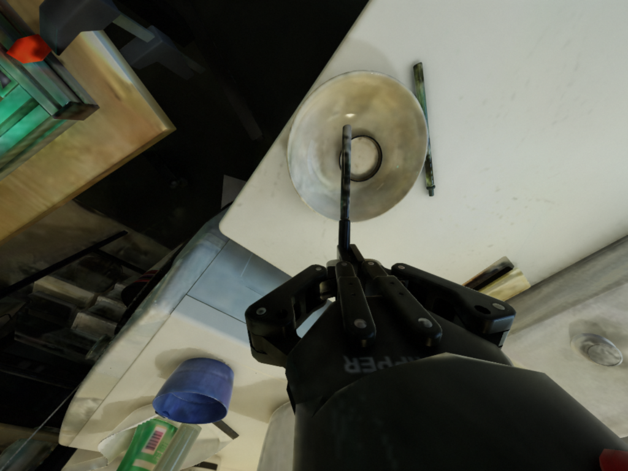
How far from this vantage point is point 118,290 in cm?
107.7

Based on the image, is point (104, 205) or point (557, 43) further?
point (104, 205)

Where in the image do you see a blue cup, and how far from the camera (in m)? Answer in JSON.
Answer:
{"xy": [203, 397], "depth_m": 0.325}

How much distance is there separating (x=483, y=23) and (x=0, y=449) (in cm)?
176.9

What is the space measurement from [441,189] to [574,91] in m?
0.154

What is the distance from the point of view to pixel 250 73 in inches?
36.01

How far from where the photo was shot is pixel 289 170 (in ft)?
0.615

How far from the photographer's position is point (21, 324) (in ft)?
2.872

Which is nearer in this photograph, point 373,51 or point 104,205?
point 373,51

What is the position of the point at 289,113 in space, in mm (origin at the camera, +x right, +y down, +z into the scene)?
(-136, -669, 996)

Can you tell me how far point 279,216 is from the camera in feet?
0.869

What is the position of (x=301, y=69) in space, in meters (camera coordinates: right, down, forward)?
(-0.063, -0.830, 0.910)

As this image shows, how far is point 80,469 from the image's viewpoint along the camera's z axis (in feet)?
1.229

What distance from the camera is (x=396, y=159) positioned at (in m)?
0.213

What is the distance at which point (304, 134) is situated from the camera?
0.197 m

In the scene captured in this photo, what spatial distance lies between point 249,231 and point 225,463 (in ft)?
2.676

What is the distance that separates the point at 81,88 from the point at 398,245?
1.745 feet

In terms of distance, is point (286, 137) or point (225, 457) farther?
point (225, 457)

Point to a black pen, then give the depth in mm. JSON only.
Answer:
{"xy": [343, 241], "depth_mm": 160}
